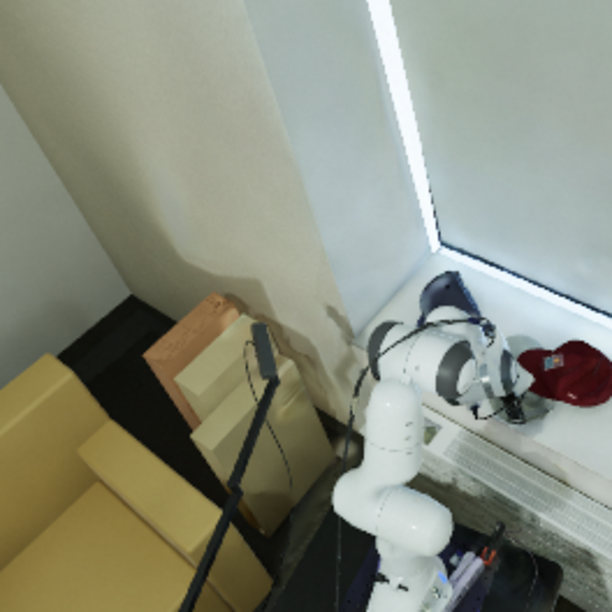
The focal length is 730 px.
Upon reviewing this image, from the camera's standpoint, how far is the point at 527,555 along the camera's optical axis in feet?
5.719

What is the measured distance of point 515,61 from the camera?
1.620 m

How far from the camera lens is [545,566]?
171.3 cm

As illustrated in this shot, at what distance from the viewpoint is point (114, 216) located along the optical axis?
3111 millimetres

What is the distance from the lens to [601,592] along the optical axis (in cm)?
198.6

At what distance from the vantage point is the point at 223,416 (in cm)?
244.6

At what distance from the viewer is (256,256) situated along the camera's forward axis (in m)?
2.379

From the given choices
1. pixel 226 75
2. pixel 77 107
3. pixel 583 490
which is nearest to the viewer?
pixel 226 75

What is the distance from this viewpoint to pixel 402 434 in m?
1.335

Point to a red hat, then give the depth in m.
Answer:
(596, 383), 1.917 m

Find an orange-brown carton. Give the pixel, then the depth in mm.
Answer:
(163,351), 2559 mm

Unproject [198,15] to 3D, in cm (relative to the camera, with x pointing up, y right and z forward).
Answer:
(65.8, -24.0, 165.9)

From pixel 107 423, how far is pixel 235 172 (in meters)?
1.056

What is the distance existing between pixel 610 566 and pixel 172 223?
1801mm

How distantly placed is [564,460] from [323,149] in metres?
1.030

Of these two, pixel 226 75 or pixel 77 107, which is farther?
pixel 77 107

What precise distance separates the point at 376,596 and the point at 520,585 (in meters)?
0.347

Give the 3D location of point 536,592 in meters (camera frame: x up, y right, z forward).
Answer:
(-0.660, 0.535, 1.683)
